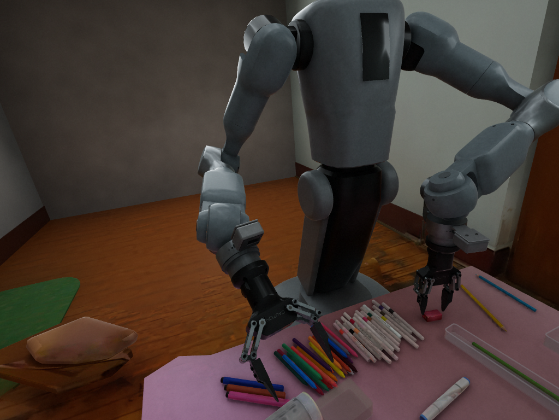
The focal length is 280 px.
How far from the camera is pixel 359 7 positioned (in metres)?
0.59

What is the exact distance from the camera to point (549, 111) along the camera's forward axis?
60.7cm

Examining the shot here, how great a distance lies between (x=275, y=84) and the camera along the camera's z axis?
25.34 inches

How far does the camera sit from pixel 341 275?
968 mm

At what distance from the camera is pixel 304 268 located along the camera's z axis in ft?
3.36

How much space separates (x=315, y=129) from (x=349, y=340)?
0.53m

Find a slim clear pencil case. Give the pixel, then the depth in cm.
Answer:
(460, 339), 60.4 cm

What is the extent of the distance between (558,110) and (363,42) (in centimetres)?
44.0

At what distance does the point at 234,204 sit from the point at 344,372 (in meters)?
0.41

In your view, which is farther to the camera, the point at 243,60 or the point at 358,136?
the point at 358,136

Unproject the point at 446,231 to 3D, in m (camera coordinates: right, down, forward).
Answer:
(0.340, 0.044, 0.575)

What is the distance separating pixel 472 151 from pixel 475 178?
0.182 feet

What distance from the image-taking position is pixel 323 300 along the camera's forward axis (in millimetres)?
1020

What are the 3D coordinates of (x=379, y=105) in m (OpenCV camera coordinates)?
(0.233, -0.244, 0.658)

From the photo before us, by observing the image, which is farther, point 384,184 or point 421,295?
point 384,184

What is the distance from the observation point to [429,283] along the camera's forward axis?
25.01 inches

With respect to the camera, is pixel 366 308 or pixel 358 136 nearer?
pixel 358 136

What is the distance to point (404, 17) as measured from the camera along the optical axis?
0.65 meters
